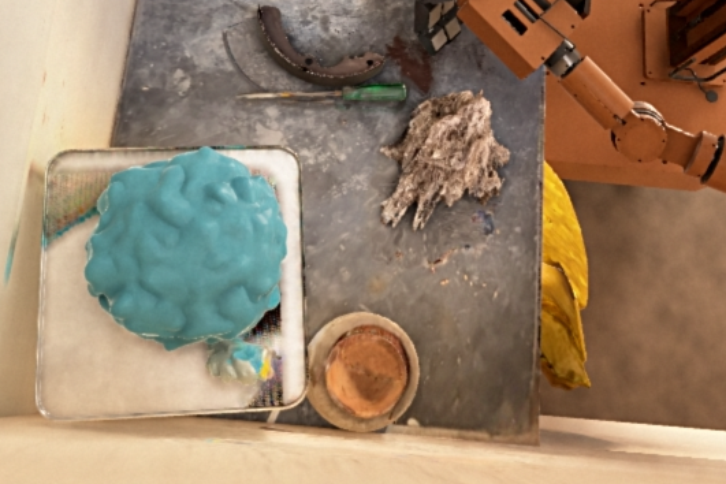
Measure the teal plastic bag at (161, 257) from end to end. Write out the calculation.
Real span: about 17.8 cm
Edge pixels: (84, 279), (285, 224)
Span in the image = sqrt((285 - 84)^2 + (279 - 224)^2) = 208 px
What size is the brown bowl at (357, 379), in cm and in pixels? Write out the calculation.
Real span: about 9.6 cm
Edge pixels: (365, 333), (365, 418)
Span in the image = 418 - 333 = 85 px
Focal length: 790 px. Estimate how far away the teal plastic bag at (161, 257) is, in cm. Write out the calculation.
Distance from the camera = focal length * real span / span in the image = 790 * 17.8 / 208 = 67.6 cm
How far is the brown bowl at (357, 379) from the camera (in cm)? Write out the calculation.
Distance from the camera = focal length * real span / span in the image = 790 * 9.6 / 85 = 89.2 cm
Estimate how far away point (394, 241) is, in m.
1.11
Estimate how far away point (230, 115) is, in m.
1.12
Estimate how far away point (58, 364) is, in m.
0.71
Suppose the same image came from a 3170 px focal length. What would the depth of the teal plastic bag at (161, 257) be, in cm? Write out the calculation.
Distance from the camera = focal length * real span / span in the image = 3170 * 17.8 / 208 = 271.3 cm
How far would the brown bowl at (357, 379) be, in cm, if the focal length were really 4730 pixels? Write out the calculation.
Distance from the camera = focal length * real span / span in the image = 4730 * 9.6 / 85 = 534.2 cm
